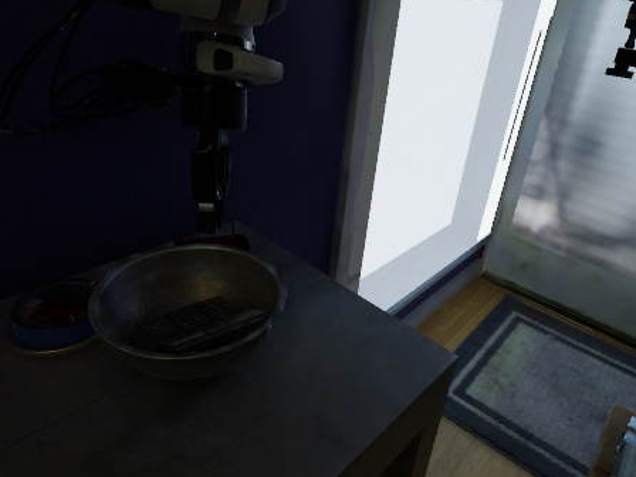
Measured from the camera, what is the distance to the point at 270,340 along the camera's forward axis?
58.7 centimetres

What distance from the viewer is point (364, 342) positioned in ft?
1.94

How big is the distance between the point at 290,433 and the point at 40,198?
43.0cm

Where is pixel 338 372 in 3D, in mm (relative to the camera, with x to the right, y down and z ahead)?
(25, 150, 547)

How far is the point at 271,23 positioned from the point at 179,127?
0.752 ft

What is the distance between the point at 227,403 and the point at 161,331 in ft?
0.33

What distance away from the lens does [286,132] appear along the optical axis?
897mm

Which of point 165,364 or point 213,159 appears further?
point 213,159

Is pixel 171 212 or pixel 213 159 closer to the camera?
pixel 213 159

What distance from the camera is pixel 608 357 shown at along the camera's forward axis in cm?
169.5

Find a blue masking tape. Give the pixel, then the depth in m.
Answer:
[73,328], 0.545 m

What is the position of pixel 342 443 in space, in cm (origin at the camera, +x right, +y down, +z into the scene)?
(2.6, 19.6, 46.9)

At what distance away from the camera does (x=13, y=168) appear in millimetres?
597

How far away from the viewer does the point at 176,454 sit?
1.487ft

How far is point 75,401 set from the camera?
0.50 metres

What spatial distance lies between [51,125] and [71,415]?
32.1 cm

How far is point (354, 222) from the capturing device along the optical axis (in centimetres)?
115.4

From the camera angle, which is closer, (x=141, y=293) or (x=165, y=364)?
(x=165, y=364)
